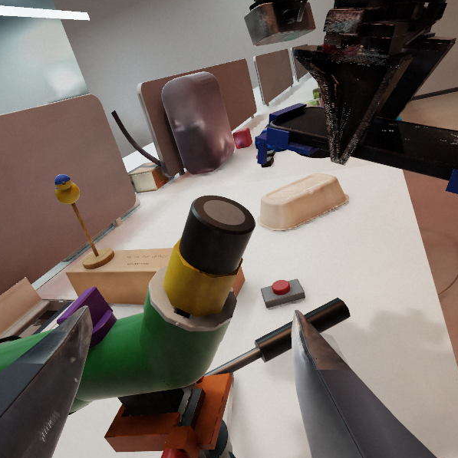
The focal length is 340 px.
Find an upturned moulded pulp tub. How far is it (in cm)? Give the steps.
Position in the image: (288, 205)
Opposite edges: (257, 220), (339, 184)
Span in pixels = sqrt((339 - 257)^2 + (220 - 184)^2) = 90 px
Actual span: about 17.7 cm
Depth = focal length * actual span / span in pixels = 340 * 17.7 / 90 = 66.9 cm
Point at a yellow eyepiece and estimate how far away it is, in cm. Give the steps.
Position in the image: (194, 274)
Opposite edges: (175, 244), (238, 271)
Span in pixels = sqrt((238 - 175)^2 + (271 - 244)^2) = 69 px
Actual span: about 3.0 cm
Depth = focal length * actual span / span in pixels = 340 * 3.0 / 69 = 14.8 cm
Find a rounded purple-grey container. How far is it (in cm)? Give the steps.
Position in the image: (201, 120)
Opposite edges: (185, 75), (212, 171)
Span in pixels = sqrt((212 - 185)^2 + (171 - 75)^2) = 100 px
Actual span: about 32.0 cm
Depth = focal length * actual span / span in pixels = 340 * 32.0 / 100 = 108.8 cm
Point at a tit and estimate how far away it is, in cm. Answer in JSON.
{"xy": [69, 192], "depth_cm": 52.6}
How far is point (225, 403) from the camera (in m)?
0.200
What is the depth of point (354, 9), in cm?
16.7
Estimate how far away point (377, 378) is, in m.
0.321
